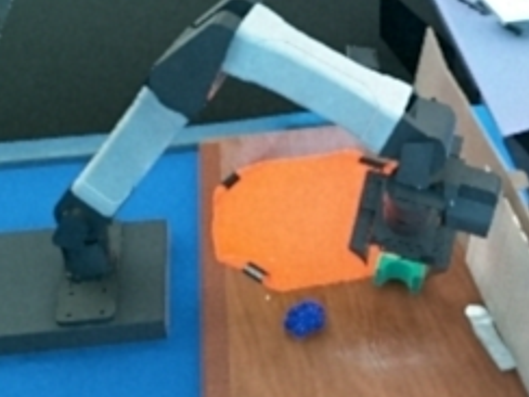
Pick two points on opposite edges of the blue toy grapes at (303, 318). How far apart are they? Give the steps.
Physical size: about 5.5 cm
Edges: (286, 327), (324, 308)
Size in pixels = sqrt((324 - 286)^2 + (327 - 308)^2) = 42 px
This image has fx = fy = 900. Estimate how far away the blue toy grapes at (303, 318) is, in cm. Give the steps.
Depth = focal length * physical size / size in pixels = 900 * 5.5 / 42 = 117.9 cm
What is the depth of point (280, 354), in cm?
108.2
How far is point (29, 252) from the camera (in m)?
1.202
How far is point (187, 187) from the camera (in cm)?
138.4
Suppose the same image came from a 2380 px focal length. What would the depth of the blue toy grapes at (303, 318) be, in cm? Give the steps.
Depth = focal length * physical size / size in pixels = 2380 * 5.5 / 42 = 311.7 cm
